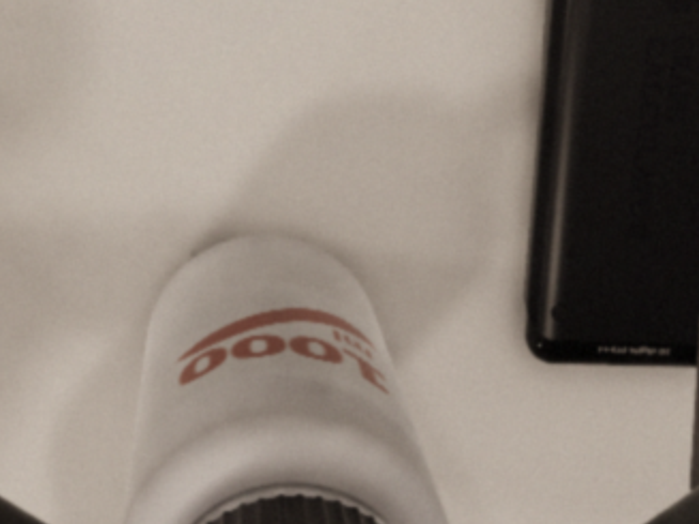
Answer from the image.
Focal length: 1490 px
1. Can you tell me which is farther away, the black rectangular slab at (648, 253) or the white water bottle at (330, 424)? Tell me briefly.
The black rectangular slab, I'd say.
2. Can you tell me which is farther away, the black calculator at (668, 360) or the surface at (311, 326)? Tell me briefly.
The black calculator at (668, 360), I'd say.
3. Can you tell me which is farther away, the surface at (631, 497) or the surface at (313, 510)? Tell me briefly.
The surface at (631, 497), I'd say.
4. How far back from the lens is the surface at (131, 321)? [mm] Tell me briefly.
It's 575 millimetres away.
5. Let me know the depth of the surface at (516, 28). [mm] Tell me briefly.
That's 559 millimetres.
